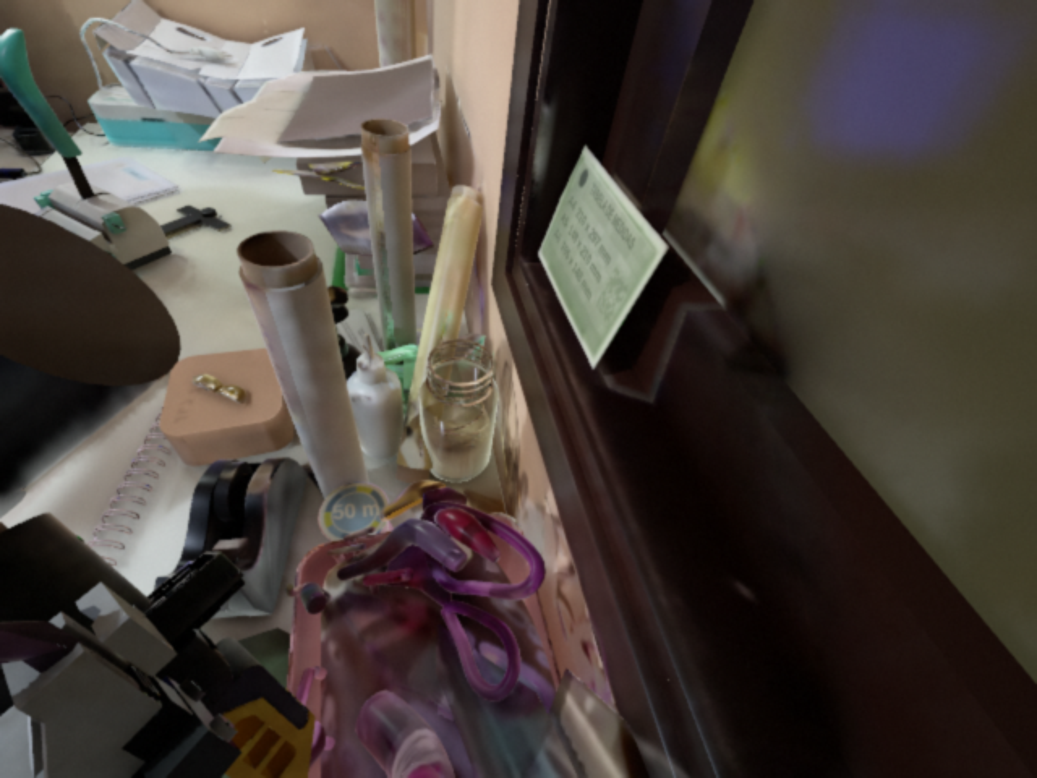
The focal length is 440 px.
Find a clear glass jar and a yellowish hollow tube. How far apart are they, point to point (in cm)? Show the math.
Clear glass jar: at (460, 407), depth: about 34.9 cm
Yellowish hollow tube: at (467, 216), depth: about 40.3 cm
Gap across the image: about 17.4 cm
Depth gap = 40.3 - 34.9 = 5.4 cm
Total distance = sqrt(gap across the image^2 + depth gap^2) = sqrt(17.4^2 + 5.4^2) = 18.2 cm
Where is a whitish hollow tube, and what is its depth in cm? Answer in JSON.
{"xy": [302, 294], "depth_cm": 21.9}
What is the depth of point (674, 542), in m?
0.177
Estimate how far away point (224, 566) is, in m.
0.152
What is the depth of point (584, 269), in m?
0.241
